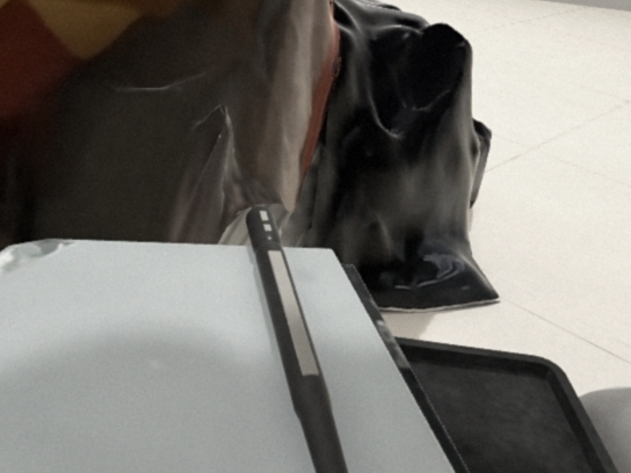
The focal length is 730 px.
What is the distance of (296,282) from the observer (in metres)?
0.23

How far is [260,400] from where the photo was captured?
177 mm

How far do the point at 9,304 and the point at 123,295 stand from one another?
3.1 centimetres

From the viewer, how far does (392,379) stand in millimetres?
195

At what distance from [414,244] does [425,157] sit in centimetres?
12.7

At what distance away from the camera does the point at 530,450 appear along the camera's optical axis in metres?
0.22

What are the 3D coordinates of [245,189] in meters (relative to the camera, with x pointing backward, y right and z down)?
(-0.397, -0.039, -0.025)

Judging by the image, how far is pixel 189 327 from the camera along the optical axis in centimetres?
19.6

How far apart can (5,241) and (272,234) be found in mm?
243

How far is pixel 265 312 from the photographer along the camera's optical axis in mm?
210

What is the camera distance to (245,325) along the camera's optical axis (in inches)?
7.98

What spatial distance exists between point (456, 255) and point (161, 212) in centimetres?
35.4

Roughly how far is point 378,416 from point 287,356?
0.089ft

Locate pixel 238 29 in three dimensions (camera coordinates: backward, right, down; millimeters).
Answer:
(-371, -40, -104)

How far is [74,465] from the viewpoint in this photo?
147mm

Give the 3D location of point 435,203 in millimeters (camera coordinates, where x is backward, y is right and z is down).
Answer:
(-635, 101, -27)

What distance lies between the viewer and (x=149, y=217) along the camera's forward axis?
1.355 feet

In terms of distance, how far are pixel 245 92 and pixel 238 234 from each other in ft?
0.30
